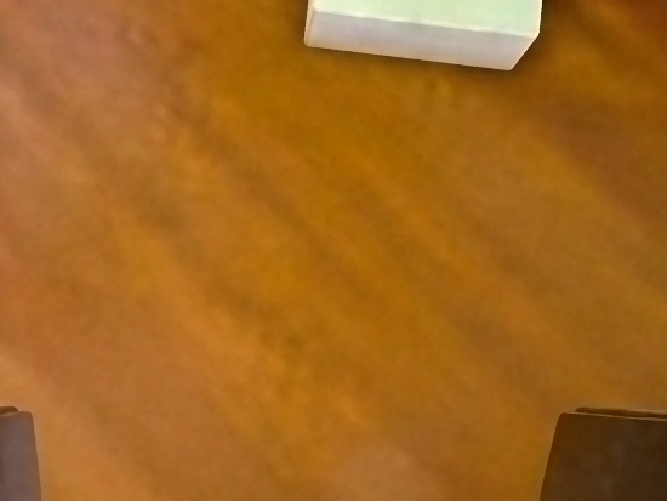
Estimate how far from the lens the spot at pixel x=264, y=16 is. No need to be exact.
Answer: About 18 centimeters
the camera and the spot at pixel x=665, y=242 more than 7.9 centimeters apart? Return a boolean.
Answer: True
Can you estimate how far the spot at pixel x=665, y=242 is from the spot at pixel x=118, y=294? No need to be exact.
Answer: About 7 centimeters
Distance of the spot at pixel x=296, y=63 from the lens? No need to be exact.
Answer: About 18 centimeters
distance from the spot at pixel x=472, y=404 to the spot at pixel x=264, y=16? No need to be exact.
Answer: About 6 centimeters
